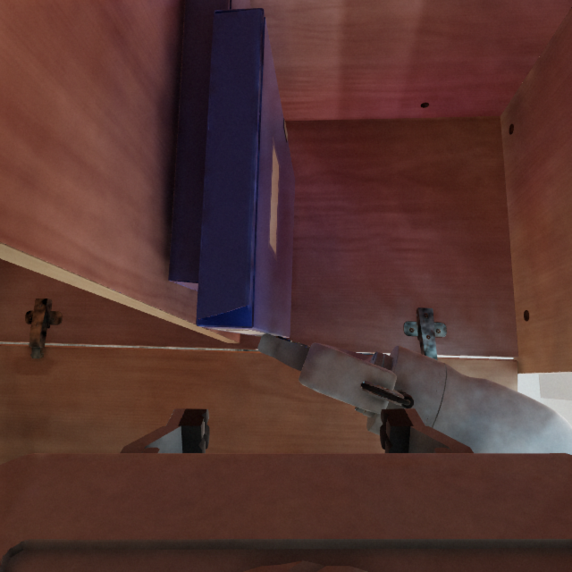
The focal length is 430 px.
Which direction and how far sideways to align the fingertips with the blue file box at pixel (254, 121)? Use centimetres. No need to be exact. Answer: Should be 3 centimetres to the left.
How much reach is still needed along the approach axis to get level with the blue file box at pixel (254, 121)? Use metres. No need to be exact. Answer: It's 0.14 metres.
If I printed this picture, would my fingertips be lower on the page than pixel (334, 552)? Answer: No.
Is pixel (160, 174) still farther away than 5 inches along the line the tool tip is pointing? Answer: yes
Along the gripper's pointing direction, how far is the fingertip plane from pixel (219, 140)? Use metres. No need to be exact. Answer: 0.14 metres from the fingertips.
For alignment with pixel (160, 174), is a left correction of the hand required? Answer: yes
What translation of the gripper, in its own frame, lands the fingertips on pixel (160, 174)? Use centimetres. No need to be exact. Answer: You'd move 10 centimetres to the left, 11 centimetres up and 16 centimetres forward.
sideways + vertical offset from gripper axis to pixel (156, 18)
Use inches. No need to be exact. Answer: In the gripper frame, pointing the fingers straight at pixel (156, 18) calls for a shift of 4 inches to the left and 9 inches up.
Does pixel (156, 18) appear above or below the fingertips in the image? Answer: Pixel (156, 18) appears above the fingertips in the image.
